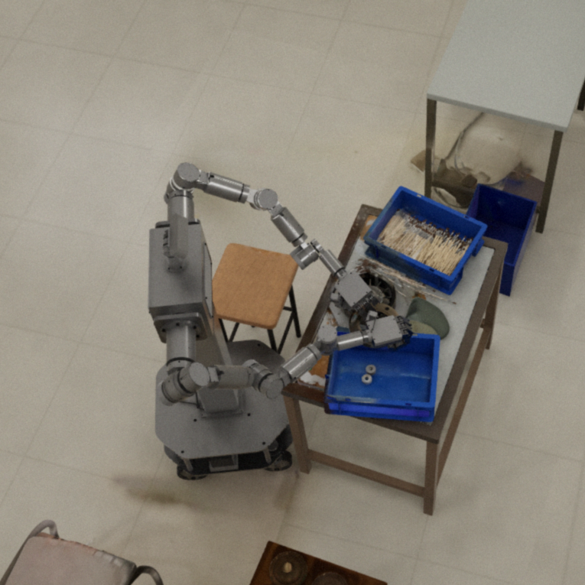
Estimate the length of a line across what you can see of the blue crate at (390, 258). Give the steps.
Physical span ≈ 40.7 cm
Opposite edges: (377, 216), (468, 260)
Span in the image = √((468 - 377)² + (260 - 216)²) = 101 px
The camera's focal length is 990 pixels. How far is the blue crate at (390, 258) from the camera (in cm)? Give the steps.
Distance = focal length · physical span / span in the image = 990 · 40.7 / 101 = 398.9 cm
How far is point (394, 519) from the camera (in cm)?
422.5
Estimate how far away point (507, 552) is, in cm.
413.5
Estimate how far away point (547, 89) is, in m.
4.436
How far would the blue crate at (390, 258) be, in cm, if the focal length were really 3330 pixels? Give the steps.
Distance = focal length · physical span / span in the image = 3330 · 40.7 / 101 = 1341.9 cm
